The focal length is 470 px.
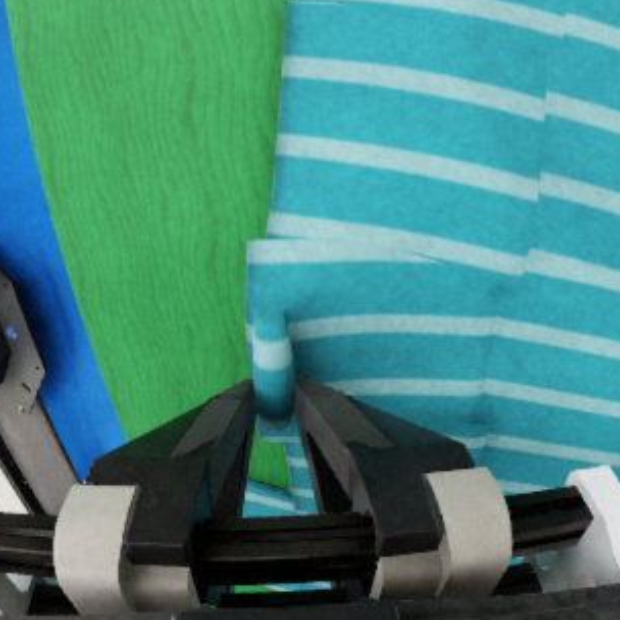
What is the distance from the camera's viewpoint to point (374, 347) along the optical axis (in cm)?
16.6

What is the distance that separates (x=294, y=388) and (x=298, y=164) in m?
0.073

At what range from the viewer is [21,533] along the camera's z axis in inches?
2.98

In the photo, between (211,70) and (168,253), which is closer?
(211,70)

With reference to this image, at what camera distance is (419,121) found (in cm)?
13.6

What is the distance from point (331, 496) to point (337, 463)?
2.9 centimetres

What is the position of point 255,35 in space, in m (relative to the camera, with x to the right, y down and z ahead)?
(-0.016, -0.097, 0.145)

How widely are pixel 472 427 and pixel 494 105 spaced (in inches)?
4.68

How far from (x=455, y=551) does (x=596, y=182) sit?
0.124 m

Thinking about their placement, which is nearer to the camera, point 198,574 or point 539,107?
point 198,574

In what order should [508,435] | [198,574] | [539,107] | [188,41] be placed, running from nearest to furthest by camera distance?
[198,574], [539,107], [188,41], [508,435]

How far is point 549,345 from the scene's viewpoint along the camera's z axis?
0.518 feet

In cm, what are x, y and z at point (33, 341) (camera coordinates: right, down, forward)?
(-22.7, 2.0, 34.0)

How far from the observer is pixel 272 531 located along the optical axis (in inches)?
3.12

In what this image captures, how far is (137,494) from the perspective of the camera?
0.074 meters

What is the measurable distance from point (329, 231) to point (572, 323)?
3.64 inches

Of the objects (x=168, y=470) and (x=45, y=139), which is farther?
(x=45, y=139)

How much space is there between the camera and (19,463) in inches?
21.31

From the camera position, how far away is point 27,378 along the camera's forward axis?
366mm

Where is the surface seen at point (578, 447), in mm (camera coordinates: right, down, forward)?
(116, 54, 171)

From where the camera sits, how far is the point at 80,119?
0.176 metres

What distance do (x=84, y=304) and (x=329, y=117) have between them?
0.159 meters

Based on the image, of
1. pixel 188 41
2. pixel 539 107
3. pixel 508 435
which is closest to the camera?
pixel 539 107
